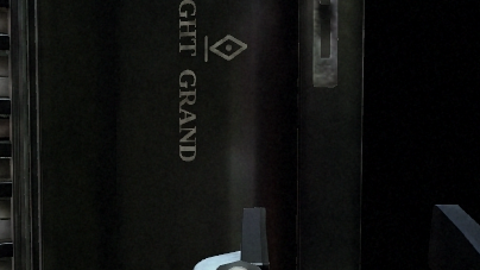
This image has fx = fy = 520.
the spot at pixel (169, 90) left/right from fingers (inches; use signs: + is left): 3
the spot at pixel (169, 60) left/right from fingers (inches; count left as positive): 3
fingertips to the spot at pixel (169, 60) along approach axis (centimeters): 12
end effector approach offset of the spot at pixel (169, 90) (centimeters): 11
